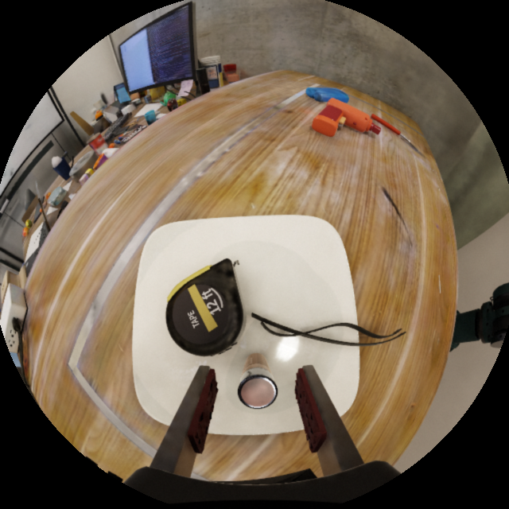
**Question:** left/right distance from the fingertips to the spot at pixel (199, 122)
**Answer:** 5 inches to the left.

**Question:** Looking at this photo, what's the depth of the black tape measure at pixel (206, 328)?
**Answer:** 5 inches.

**Question:** To center the gripper on the black tape measure at pixel (206, 328), go left or right?
**Answer:** Left.

